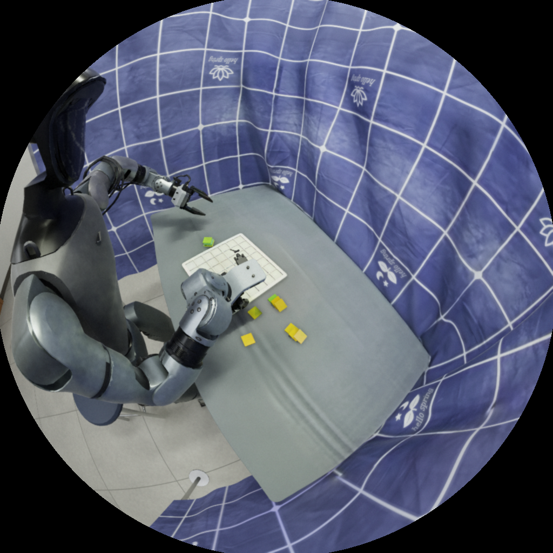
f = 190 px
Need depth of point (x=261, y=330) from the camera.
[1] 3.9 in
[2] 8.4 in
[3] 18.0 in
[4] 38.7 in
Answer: [3]
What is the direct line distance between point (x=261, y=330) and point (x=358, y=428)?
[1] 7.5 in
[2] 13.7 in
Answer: [2]
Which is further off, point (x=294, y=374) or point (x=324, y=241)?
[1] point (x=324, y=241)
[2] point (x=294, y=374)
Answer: [1]
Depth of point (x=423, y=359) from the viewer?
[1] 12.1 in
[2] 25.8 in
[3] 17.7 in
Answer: [3]
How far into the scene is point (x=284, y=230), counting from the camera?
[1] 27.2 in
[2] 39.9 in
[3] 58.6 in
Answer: [1]
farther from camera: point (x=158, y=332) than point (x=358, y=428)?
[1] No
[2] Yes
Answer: [2]
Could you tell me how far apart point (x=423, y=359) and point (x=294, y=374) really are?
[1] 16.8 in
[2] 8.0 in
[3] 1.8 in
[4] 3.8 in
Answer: [1]
